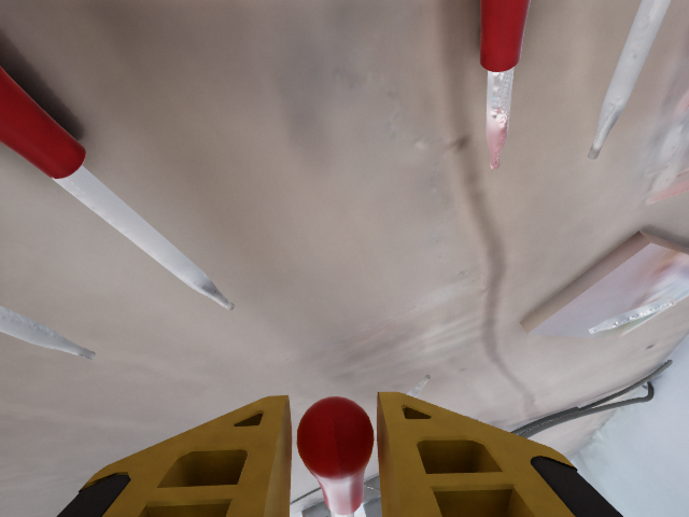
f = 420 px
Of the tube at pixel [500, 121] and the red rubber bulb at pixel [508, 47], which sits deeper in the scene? the tube
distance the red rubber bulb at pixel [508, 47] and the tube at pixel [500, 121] 25 millimetres
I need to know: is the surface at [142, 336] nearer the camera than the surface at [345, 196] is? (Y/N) N
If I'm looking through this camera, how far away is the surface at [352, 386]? 275 millimetres
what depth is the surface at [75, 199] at 113 millimetres
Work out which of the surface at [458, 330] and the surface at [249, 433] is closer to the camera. the surface at [249, 433]
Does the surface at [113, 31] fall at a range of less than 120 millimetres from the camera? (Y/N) Y
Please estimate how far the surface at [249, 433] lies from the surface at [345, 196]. 90 millimetres
